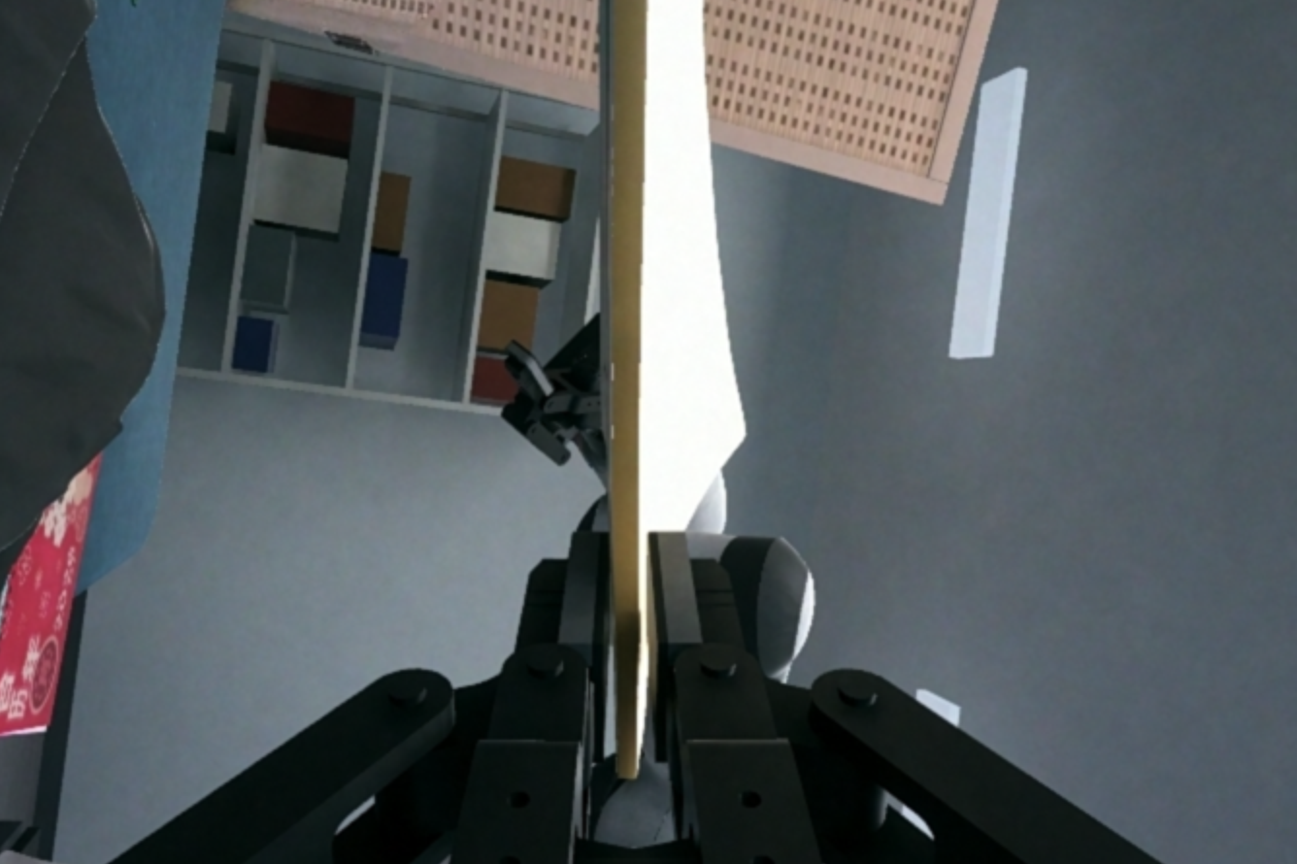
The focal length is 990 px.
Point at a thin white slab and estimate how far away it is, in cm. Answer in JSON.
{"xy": [665, 175], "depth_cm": 22.6}
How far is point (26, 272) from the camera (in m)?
0.44
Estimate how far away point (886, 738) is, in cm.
12.4
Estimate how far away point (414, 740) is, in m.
0.12
